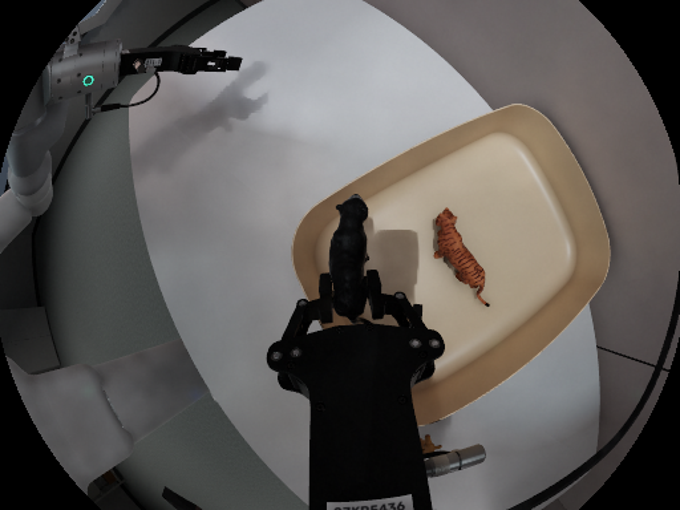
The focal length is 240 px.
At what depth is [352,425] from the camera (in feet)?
0.260

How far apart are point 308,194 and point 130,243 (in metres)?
1.666

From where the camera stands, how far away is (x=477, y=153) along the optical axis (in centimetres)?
26.4

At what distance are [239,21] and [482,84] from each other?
0.541 m

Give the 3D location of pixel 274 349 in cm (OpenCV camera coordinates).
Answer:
(-3.4, 4.8, 11.3)

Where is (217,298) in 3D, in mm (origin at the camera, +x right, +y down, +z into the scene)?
(-173, 61, 305)

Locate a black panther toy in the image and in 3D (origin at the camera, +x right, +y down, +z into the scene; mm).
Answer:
(344, 270), at (3, 10, 152)

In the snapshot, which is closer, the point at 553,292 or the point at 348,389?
the point at 348,389

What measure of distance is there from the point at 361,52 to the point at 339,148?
197mm

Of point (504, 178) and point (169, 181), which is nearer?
point (504, 178)

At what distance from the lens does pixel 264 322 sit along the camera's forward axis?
29.5cm

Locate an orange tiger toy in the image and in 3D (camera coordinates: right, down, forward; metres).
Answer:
(470, 268), at (0.130, 0.014, 0.215)

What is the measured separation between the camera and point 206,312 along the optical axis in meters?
0.307

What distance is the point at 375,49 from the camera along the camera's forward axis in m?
0.294

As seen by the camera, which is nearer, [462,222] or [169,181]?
[462,222]

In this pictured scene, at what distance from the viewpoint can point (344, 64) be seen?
0.978 feet

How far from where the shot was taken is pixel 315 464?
0.216ft

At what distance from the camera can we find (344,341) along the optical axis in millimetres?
116

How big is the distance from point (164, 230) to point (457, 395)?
0.473 metres
